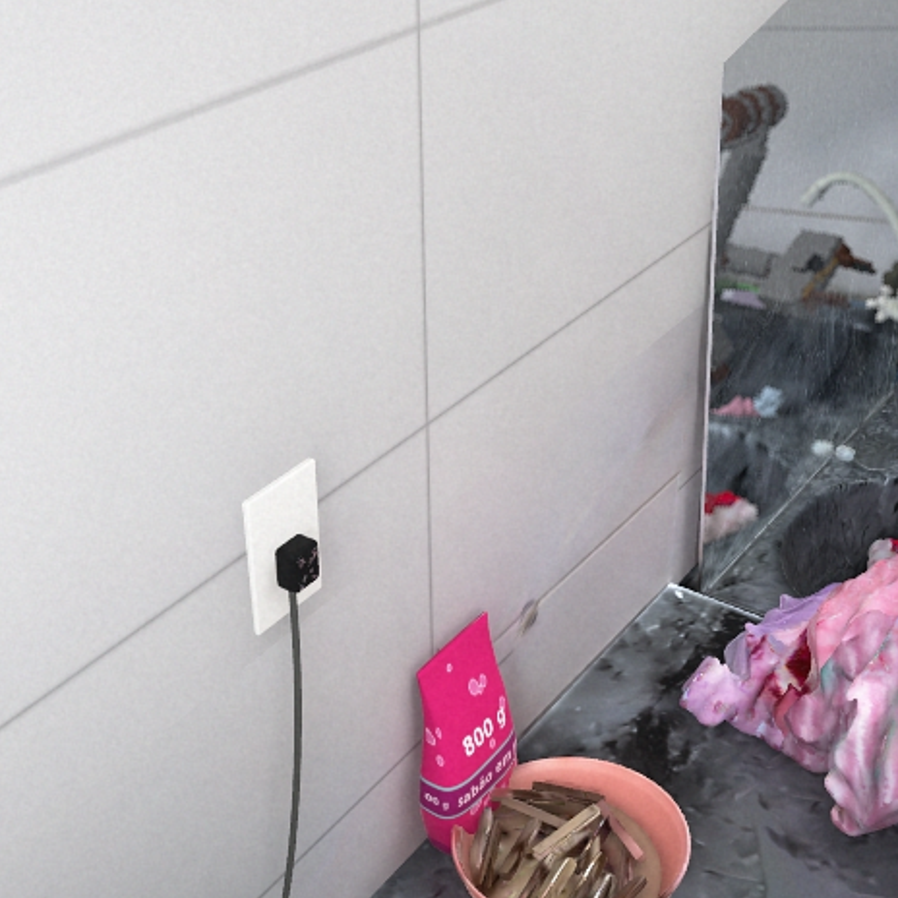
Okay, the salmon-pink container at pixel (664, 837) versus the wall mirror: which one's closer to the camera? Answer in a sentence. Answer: Of the salmon-pink container at pixel (664, 837) and the wall mirror, the lower depth value goes to the salmon-pink container.
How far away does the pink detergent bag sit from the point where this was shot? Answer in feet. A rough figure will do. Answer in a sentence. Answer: The distance from the camera to the pink detergent bag is 4 feet.
